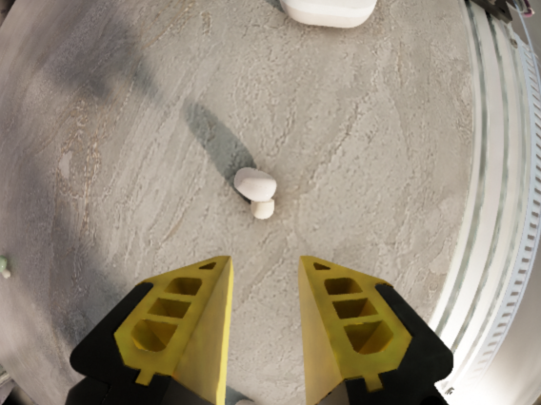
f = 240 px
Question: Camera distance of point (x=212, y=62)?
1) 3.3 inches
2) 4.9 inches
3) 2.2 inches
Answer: 2

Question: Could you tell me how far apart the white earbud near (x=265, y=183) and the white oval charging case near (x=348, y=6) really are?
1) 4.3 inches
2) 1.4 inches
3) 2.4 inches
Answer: 1

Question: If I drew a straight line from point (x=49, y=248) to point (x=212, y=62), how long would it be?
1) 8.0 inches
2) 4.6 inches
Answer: 1

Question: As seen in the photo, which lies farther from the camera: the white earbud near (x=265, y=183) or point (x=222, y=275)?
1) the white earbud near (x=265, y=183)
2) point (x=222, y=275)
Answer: 1

